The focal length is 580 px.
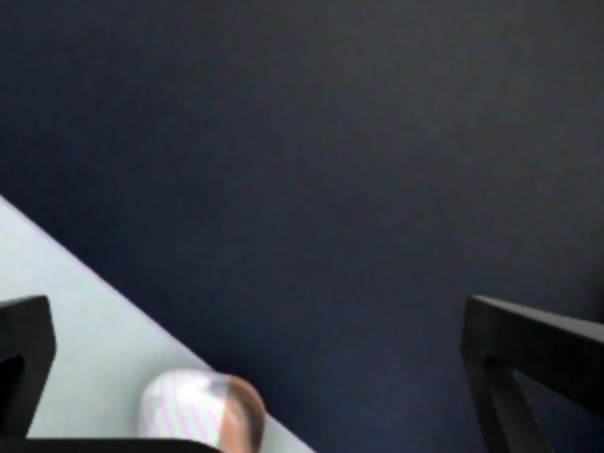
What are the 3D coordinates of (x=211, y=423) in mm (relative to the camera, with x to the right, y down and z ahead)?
(-31, 68, 201)

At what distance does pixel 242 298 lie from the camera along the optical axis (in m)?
0.220

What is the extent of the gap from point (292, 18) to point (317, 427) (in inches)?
6.05

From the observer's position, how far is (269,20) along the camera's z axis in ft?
0.688

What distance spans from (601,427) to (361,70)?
0.544 ft

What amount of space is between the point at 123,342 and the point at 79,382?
0.023m

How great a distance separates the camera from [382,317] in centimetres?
22.2

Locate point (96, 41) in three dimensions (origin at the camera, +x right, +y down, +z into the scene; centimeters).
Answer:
(-7.4, -6.7, 20.9)

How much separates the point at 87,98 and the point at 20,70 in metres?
0.026

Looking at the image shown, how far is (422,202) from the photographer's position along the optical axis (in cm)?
21.8

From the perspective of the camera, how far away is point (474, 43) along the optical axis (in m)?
0.212

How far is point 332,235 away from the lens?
21.8 cm

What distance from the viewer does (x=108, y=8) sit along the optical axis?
0.208 m

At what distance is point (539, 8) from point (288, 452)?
0.189m

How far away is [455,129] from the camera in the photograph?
0.216 m

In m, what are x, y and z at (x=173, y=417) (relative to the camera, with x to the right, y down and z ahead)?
(-0.045, 0.066, 0.200)

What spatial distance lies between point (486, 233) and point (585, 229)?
37mm

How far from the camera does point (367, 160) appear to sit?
0.216 metres
